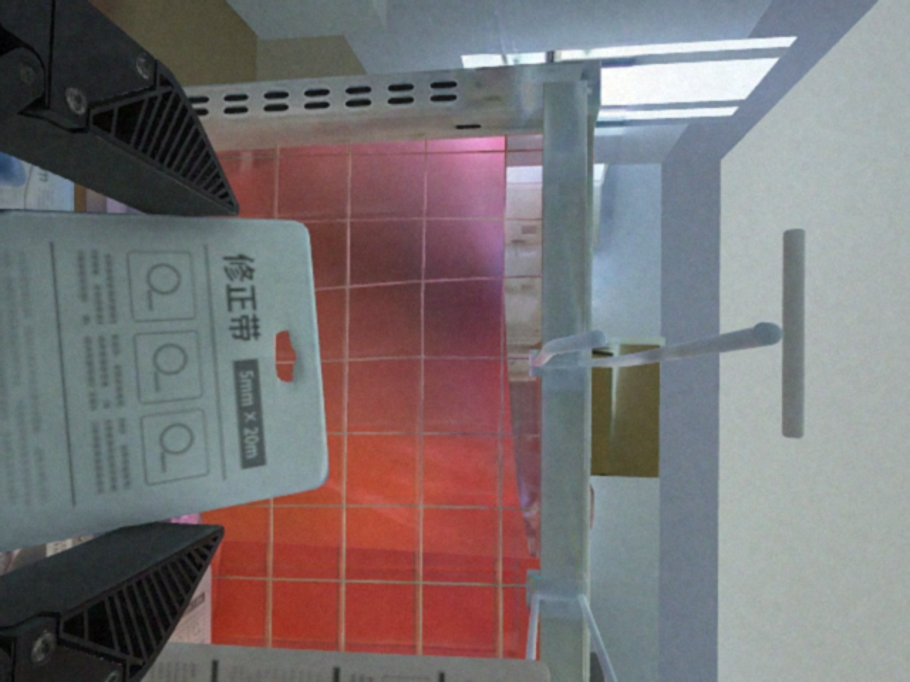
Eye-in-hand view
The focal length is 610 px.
<question>In the direction the gripper is pointing, how far off is the display rack hardware near (556, 357)? Round it.</question>
<answer>0.23 metres.</answer>
<question>What distance is the peg hook near (570, 590) from the robot's fingertips? Round it.</question>
<answer>0.30 metres.</answer>
<question>How far left or right should I steer the arm to line up with the display rack hardware near (556, 357)? Round it.</question>
<answer>Right by 0.12 metres.</answer>
